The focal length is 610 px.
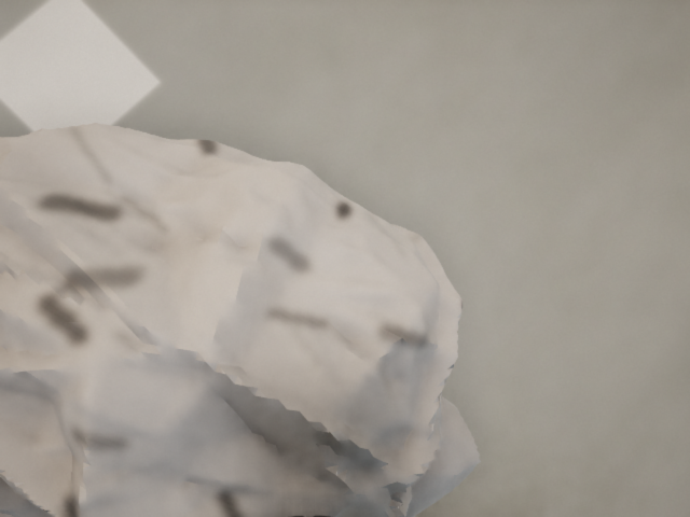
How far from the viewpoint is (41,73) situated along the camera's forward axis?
0.506 feet

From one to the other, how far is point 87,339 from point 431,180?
0.113m

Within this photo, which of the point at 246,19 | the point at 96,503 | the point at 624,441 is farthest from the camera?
the point at 624,441

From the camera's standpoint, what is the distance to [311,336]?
0.105 m

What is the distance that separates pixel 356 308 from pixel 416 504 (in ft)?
0.168

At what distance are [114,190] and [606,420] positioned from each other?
158mm

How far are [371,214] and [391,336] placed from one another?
29 millimetres

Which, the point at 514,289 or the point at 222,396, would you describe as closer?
the point at 222,396

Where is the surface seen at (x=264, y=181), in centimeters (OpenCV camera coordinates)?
(-1.5, -1.4, 11.5)

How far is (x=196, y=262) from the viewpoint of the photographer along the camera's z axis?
0.103m

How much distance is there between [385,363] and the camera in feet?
0.357

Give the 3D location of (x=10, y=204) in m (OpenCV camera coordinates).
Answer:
(-0.056, -0.009, 0.102)

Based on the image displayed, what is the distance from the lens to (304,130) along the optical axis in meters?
0.169

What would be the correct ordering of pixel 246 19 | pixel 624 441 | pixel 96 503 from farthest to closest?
pixel 624 441
pixel 246 19
pixel 96 503

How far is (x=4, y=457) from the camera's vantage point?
0.089 metres

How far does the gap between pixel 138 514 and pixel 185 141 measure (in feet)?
0.233

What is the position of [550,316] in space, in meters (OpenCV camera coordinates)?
(0.062, 0.017, 0.186)

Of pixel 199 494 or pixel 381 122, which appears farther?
pixel 381 122

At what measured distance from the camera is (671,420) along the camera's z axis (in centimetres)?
19.6

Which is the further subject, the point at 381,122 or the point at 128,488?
the point at 381,122

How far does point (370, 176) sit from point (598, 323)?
85mm

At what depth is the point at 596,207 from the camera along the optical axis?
0.190 m

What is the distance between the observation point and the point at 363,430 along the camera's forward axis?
104mm
